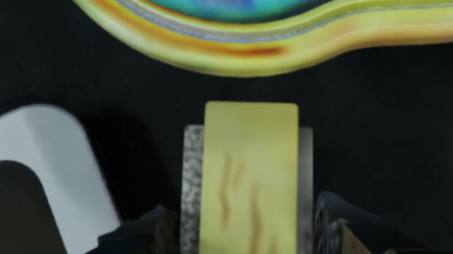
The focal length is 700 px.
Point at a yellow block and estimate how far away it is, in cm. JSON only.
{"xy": [269, 135], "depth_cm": 18.6}
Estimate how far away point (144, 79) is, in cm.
28.6
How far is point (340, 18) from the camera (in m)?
0.161
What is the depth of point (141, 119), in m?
0.281
